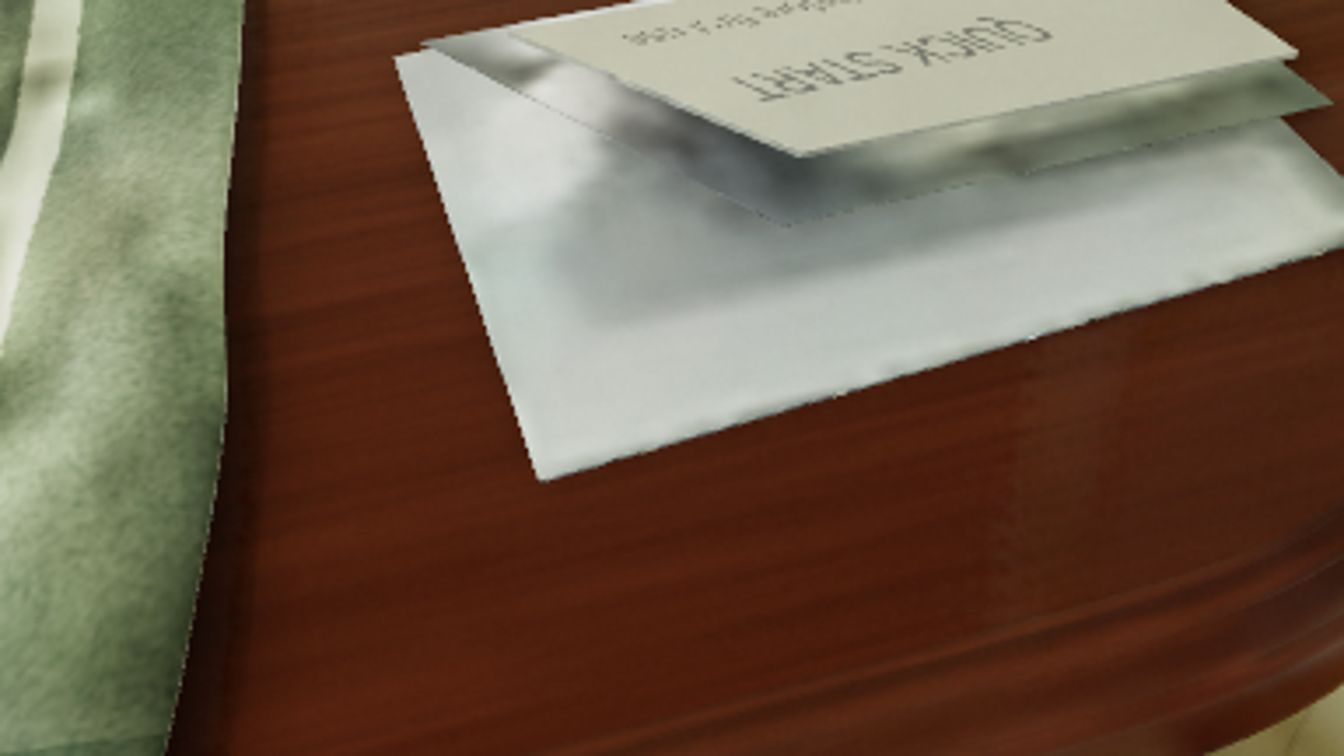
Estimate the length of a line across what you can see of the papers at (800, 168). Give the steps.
True size ≈ 18.6 cm
Edges: (465, 267), (1270, 31)
Size in the image = √((1270 − 465)² + (267 − 31)²) = 839 px
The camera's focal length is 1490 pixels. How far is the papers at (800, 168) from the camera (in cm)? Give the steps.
Depth = focal length × true size / size in the image = 1490 × 18.6 / 839 = 33.0 cm
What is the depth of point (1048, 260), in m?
0.294
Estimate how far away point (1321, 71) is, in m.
0.337
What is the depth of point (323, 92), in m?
0.332
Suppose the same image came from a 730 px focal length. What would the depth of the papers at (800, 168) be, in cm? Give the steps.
Depth = focal length × true size / size in the image = 730 × 18.6 / 839 = 16.2 cm
